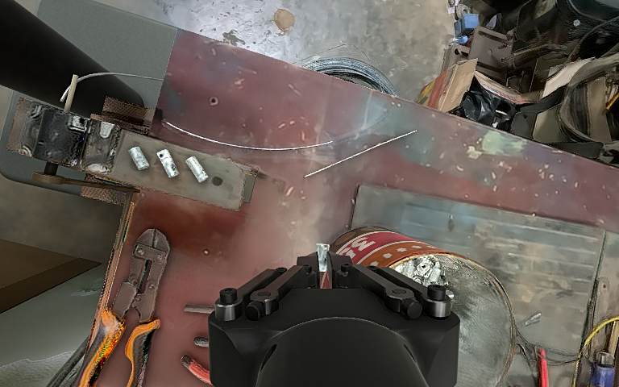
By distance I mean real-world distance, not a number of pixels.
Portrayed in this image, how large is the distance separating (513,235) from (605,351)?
0.789ft

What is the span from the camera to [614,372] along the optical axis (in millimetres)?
447

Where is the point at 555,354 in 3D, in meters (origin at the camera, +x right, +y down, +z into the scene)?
(0.362, 0.236, 0.456)

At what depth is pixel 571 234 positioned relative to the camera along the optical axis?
0.45 m

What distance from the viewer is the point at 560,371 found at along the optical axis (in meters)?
0.46

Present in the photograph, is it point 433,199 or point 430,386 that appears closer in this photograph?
point 430,386

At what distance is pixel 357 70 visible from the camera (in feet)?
4.10

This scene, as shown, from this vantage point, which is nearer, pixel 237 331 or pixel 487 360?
pixel 237 331

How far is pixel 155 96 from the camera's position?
92.8cm

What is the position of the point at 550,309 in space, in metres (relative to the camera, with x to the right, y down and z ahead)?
(0.351, 0.169, 0.452)

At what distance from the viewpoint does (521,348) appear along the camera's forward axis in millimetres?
442

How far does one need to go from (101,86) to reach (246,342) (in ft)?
2.54

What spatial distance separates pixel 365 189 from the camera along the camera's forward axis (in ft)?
1.33

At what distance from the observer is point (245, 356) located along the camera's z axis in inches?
3.91

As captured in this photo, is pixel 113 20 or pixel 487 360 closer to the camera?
pixel 487 360

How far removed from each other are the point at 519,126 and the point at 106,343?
3.872ft

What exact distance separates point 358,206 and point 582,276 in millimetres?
361
